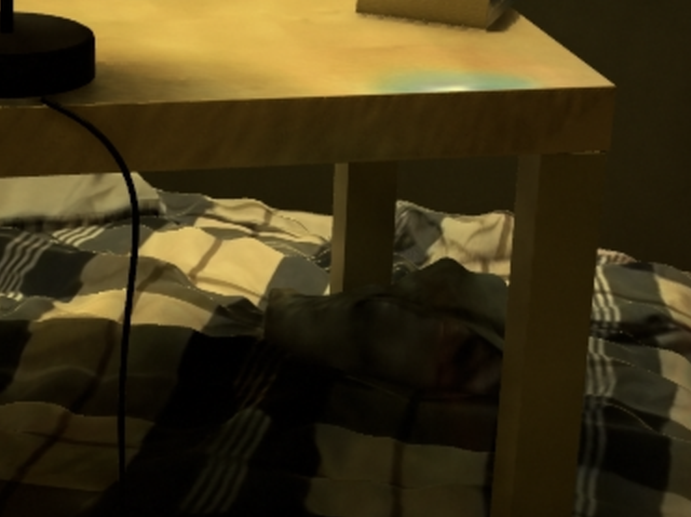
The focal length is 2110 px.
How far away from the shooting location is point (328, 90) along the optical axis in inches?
57.47

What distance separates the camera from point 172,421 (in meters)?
1.94

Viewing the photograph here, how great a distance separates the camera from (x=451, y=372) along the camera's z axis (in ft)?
6.36

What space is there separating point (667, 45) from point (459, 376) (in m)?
1.71

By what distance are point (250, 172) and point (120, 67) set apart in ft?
7.40

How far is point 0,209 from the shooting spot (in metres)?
2.28

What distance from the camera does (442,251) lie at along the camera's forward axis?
236.1 cm

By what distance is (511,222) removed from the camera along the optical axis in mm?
2390

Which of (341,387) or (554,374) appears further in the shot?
(341,387)

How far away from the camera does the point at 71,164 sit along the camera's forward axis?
141.5 centimetres

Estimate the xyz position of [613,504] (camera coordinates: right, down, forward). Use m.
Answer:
(0.230, 0.212, 1.813)

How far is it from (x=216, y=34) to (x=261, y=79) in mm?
120

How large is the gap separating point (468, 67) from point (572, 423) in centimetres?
28.3

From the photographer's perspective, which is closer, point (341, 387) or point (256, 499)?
point (256, 499)

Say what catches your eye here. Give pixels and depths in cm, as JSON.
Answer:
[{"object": "table lamp", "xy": [58, 58], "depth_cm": 140.8}, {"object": "gray cloth", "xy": [380, 333], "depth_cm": 194.7}]

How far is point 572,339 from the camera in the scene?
156.8 cm

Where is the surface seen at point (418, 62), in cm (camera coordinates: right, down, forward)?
(5.3, -14.3, 153.7)

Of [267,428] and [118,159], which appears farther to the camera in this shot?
[267,428]
